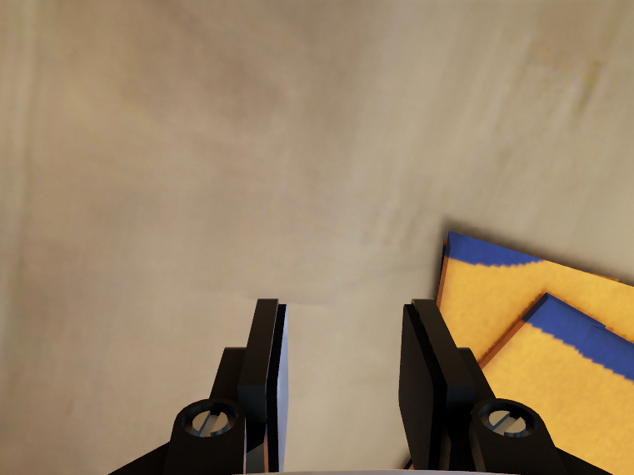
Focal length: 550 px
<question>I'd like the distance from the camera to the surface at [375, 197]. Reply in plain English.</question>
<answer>The camera is 21.5 cm from the surface at [375, 197].</answer>
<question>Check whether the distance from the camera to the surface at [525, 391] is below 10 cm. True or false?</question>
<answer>false</answer>
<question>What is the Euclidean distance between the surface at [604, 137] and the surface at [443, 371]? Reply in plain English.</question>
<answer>Straight line: 14.8 cm.</answer>
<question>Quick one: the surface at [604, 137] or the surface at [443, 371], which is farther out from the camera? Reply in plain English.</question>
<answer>The more distant is the surface at [604, 137].</answer>
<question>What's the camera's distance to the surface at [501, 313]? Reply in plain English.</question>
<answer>22.1 cm or so.</answer>
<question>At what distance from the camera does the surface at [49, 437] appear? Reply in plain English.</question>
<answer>Approximately 25.1 cm.</answer>
